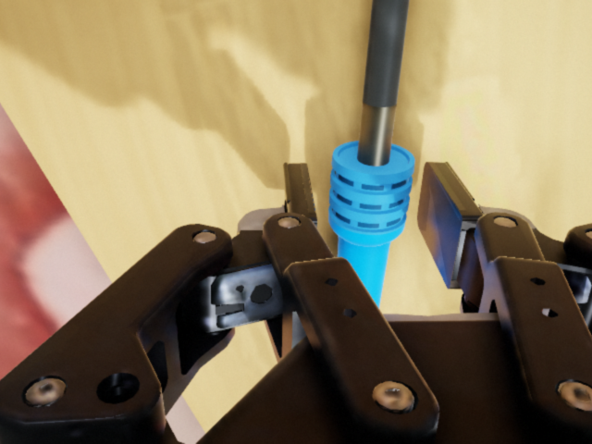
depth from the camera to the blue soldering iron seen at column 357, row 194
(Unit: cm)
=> 15.6 centimetres
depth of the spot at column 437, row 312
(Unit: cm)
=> 20.6 centimetres
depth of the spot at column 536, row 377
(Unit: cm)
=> 7.8 centimetres
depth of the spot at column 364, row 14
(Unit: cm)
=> 15.5 centimetres
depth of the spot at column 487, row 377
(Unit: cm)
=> 8.6 centimetres
